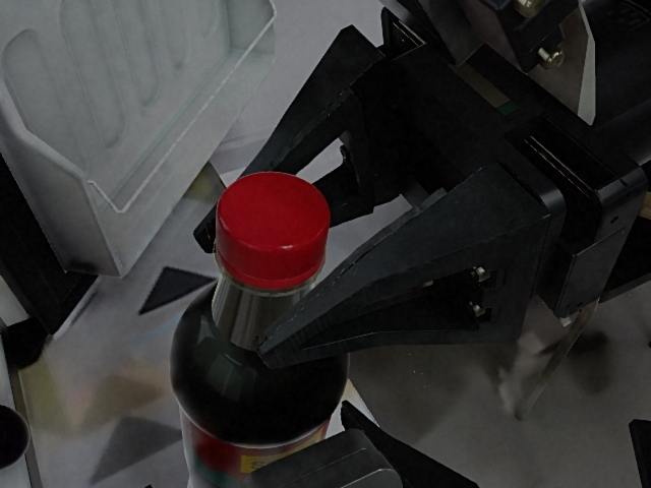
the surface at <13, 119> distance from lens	37.8 centimetres.
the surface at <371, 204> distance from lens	22.2 centimetres.
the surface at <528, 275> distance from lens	15.8 centimetres.
